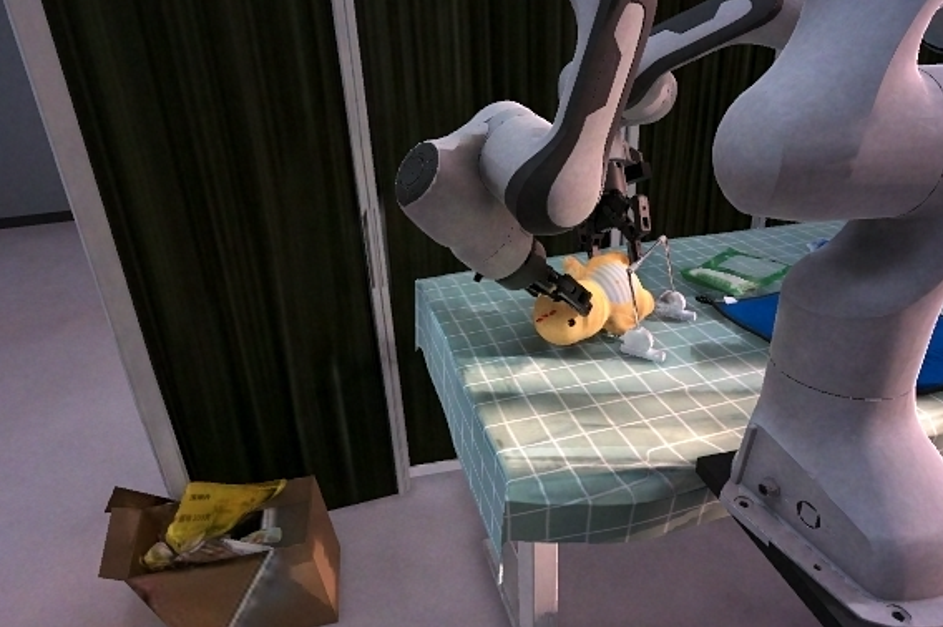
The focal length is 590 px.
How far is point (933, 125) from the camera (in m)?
0.39
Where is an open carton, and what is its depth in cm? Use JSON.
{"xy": [229, 592], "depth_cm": 122.3}
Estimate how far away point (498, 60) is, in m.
1.26
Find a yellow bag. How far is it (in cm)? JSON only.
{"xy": [201, 501], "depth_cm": 130.9}
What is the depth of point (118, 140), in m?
1.11
